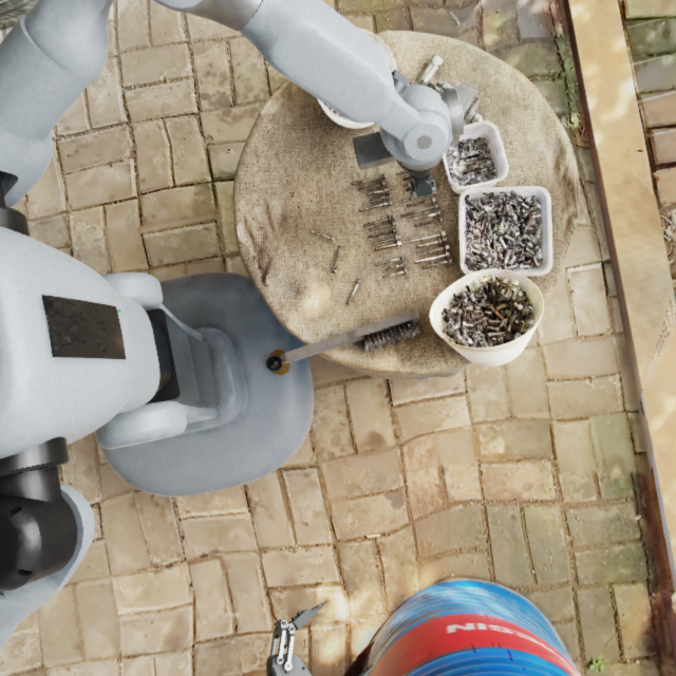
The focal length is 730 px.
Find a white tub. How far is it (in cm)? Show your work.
Position in the image: (503, 351)
Edges: (457, 351), (519, 274)
Size in pixels = √((519 - 457)² + (351 - 274)²) = 99 px
Real size ≈ 15.9 cm
Distance from the camera = focal length × real size / size in pixels = 730 × 15.9 / 99 = 117.2 cm
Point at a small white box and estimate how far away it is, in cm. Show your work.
Position in the image: (493, 138)
Edges: (443, 164), (503, 149)
Size in pixels = √((503 - 443)² + (164 - 149)²) = 62 px
Real size ≈ 10.0 cm
Distance from the camera = focal length × real size / size in pixels = 730 × 10.0 / 62 = 117.7 cm
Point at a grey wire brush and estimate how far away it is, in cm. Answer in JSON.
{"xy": [388, 326], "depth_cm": 119.2}
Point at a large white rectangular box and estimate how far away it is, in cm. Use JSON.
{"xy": [546, 202], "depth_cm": 119.1}
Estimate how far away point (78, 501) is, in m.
0.841
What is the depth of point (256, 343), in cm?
184.1
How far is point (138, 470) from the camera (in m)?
1.834
